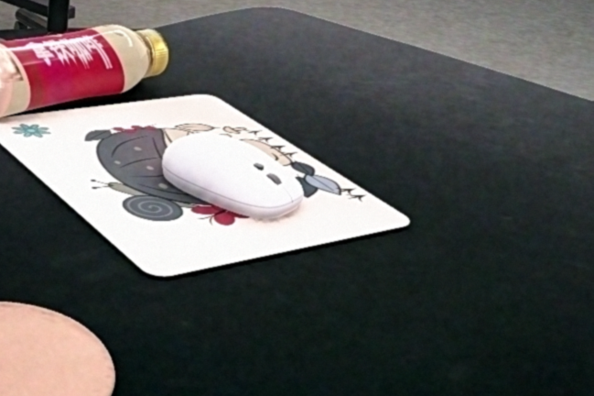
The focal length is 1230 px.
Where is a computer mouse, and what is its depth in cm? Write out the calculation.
Location: (202, 160)
Edge pixels: (166, 148), (301, 202)
Apparent size = √((301 - 166)² + (202 - 148)²) = 145 px
True size ≈ 10.0 cm
Depth = focal length × true size / apparent size = 1230 × 10.0 / 145 = 84.8 cm
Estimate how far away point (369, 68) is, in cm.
116.3
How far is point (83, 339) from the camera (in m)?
0.635
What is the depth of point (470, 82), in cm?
115.7
